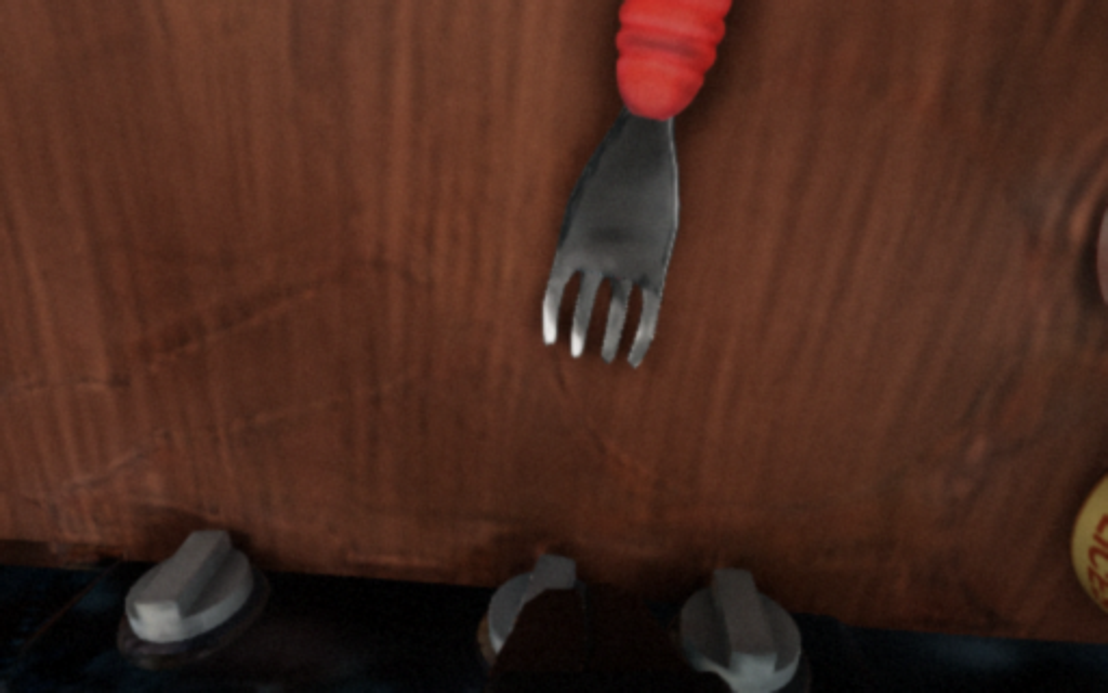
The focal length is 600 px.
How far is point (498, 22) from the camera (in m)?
0.12
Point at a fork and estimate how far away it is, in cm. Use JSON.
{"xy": [652, 66], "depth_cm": 10.7}
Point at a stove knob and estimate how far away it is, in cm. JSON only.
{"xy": [174, 598], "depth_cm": 14.4}
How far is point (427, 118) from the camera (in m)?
0.13
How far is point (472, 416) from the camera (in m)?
0.15
